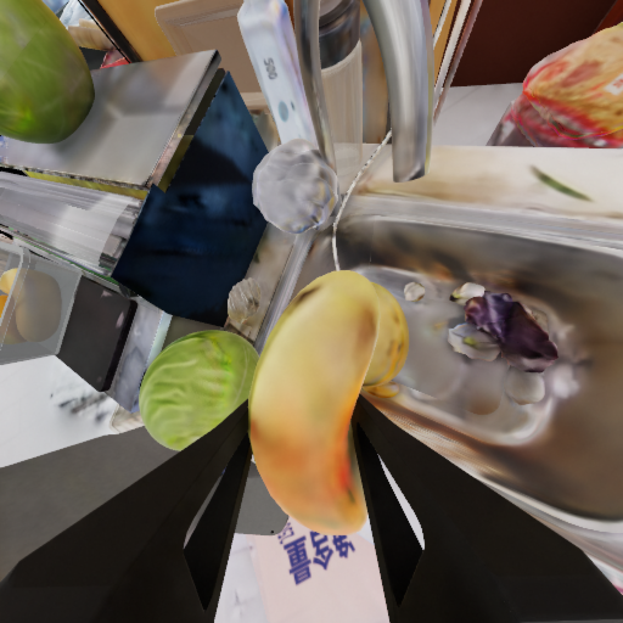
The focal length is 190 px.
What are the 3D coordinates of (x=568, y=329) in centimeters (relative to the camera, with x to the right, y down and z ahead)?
(43.8, 3.0, 32.6)

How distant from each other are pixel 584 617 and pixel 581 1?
77.69 inches

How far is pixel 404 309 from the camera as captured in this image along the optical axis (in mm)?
451

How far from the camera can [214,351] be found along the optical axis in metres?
0.213

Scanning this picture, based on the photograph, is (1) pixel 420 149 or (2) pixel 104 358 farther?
(2) pixel 104 358

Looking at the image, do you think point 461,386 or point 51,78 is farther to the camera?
point 461,386

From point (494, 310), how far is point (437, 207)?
238 millimetres

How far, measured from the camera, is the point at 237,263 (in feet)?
1.086

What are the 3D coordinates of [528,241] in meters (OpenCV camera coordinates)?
(0.295, -0.095, 0.261)

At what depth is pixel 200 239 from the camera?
25.6 cm

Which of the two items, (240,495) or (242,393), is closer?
(240,495)

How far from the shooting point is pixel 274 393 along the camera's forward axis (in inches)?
2.84

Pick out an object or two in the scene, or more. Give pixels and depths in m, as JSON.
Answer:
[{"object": "steel tap", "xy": [391, 29], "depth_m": 0.074}, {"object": "yellow curved fruit", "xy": [307, 349], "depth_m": 0.069}, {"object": "crumpled plastic bag", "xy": [293, 187], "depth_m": 0.246}, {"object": "vegetable scrap", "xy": [467, 291], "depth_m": 0.385}]

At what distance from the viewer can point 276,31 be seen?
221 millimetres

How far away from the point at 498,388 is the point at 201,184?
0.605 meters

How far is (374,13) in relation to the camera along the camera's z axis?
7.5cm

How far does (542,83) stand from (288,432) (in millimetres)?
1030

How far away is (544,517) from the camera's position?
0.648 feet
